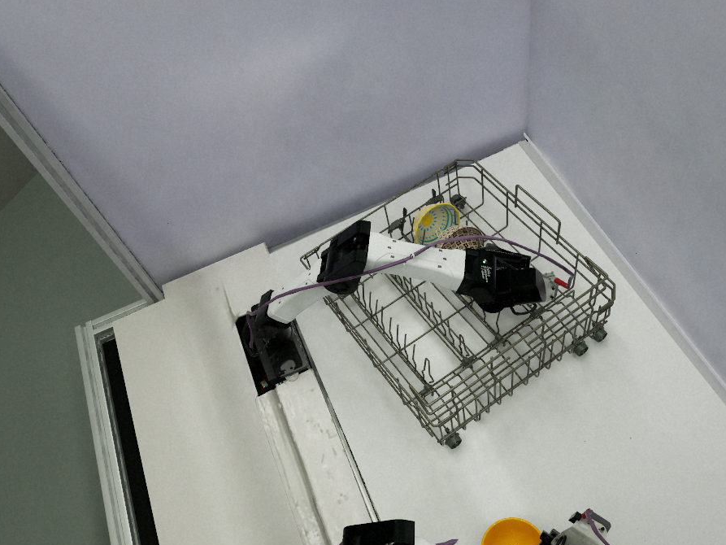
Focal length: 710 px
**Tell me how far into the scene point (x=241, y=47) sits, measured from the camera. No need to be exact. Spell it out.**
one hundred thirty-four centimetres

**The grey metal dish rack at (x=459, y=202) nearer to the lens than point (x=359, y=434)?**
no

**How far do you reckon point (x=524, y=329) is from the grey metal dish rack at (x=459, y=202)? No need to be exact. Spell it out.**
thirty-six centimetres

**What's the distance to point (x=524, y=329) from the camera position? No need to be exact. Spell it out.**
one hundred fifty-three centimetres

